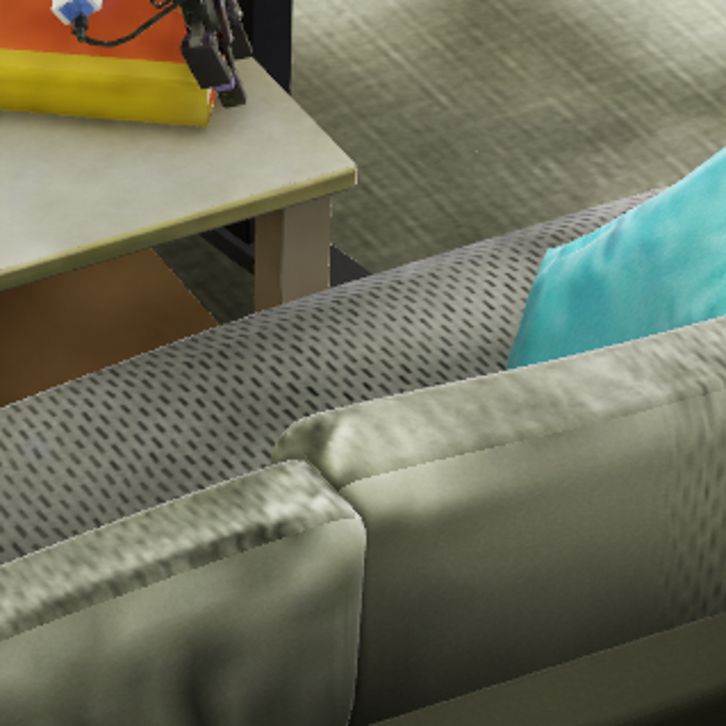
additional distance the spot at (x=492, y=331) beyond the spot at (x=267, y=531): 2.4 feet
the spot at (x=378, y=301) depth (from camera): 14.1 feet
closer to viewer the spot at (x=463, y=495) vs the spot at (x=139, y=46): the spot at (x=463, y=495)
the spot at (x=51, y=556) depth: 11.5 feet
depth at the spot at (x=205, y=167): 14.5 feet
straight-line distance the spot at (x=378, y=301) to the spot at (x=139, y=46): 1.2 feet
